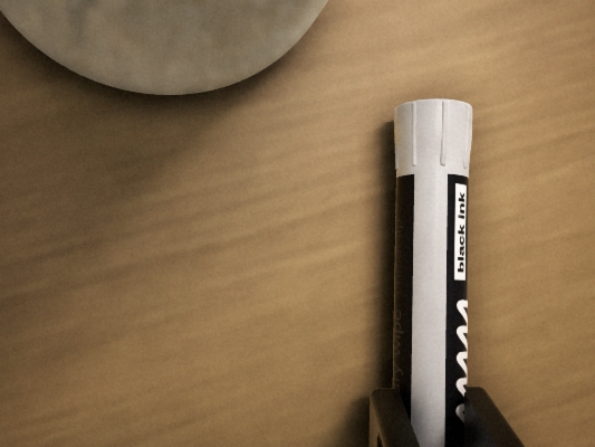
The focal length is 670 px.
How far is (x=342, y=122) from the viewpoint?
173 mm

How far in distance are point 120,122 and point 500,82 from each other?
0.338 feet

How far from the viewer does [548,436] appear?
18.0 cm

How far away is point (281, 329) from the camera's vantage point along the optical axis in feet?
0.54

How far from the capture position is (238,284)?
0.16 meters

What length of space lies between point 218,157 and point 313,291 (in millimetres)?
41

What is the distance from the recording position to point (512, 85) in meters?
0.19

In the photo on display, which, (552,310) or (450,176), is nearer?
(450,176)

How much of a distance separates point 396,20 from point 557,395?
10.9 cm

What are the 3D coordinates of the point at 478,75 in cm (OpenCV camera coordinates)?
(4.9, -4.0, 18.4)

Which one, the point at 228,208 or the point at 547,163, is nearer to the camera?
the point at 228,208

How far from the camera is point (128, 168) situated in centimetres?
15.9

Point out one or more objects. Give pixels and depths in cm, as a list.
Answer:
- dry erase marker [429,307]: 15.6 cm

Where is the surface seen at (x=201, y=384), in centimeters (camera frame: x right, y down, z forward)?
(-2.3, 3.9, 15.9)

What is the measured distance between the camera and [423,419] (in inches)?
6.06

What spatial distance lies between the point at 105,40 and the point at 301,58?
0.06m

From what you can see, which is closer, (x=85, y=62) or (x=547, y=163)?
(x=85, y=62)

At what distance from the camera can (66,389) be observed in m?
0.15
